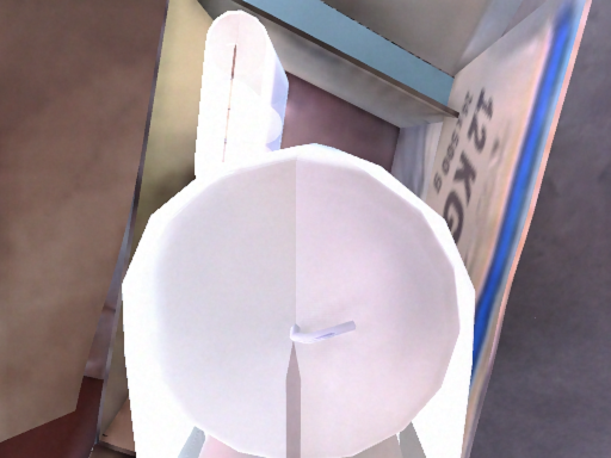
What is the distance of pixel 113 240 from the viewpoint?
30.3cm

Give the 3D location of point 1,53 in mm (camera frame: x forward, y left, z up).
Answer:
(229, 186, 108)

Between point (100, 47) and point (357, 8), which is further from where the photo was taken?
point (357, 8)

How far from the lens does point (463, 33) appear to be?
299mm

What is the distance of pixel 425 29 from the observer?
0.984 feet

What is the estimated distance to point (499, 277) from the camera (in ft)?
0.788

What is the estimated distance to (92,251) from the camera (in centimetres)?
29.7

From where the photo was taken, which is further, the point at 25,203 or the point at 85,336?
the point at 85,336

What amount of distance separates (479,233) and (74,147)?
0.292 m

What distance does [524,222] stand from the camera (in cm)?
23.0

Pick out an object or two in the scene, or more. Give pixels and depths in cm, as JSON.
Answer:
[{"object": "tall pack", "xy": [247, 96], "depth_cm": 30.3}]

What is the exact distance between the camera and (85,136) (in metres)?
0.267

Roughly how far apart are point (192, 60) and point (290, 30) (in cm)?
12.2

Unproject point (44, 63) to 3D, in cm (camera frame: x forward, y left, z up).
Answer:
(24.2, 16.8, 10.7)

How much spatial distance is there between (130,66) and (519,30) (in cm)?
26.8

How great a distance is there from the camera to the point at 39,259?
27.7 centimetres

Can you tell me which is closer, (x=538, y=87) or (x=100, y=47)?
(x=538, y=87)

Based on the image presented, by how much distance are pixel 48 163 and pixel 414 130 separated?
1.135 feet
